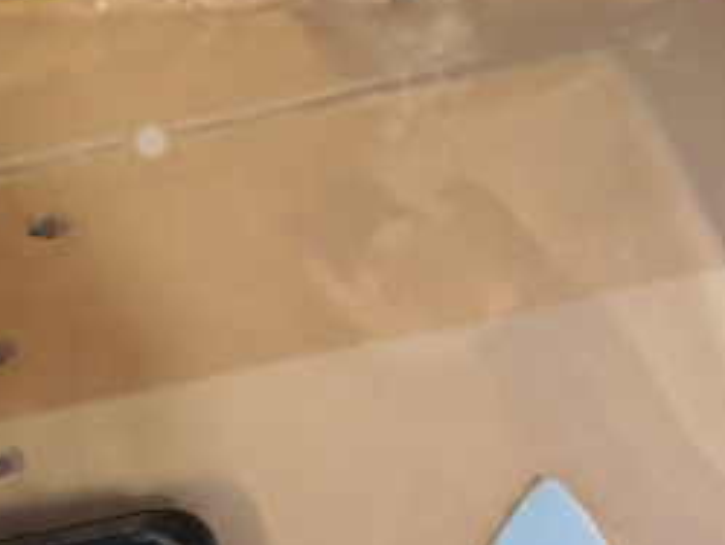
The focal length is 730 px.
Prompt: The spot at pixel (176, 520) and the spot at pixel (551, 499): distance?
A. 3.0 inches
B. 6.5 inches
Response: A. 3.0 inches

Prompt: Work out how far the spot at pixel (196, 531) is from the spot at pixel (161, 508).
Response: 0.4 inches.

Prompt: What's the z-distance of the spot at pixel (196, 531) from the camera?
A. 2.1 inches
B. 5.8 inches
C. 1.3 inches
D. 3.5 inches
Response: B. 5.8 inches

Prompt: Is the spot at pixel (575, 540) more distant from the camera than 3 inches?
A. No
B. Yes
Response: B. Yes

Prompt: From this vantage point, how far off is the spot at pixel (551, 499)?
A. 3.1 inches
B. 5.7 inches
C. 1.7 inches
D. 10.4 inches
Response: B. 5.7 inches

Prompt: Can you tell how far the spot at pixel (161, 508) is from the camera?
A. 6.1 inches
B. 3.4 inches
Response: A. 6.1 inches

